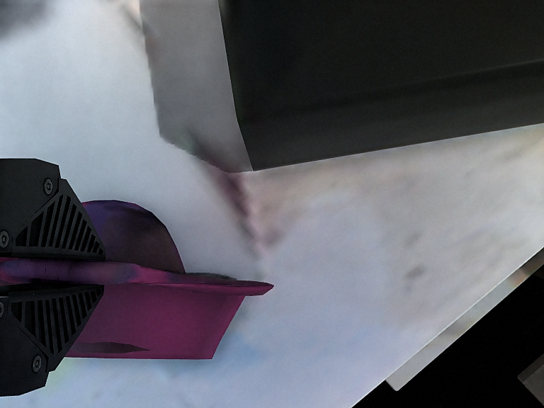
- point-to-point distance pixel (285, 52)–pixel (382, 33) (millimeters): 36
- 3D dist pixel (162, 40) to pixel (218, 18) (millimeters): 29
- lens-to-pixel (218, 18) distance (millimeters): 248
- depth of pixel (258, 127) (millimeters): 200
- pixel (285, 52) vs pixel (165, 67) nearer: pixel (285, 52)
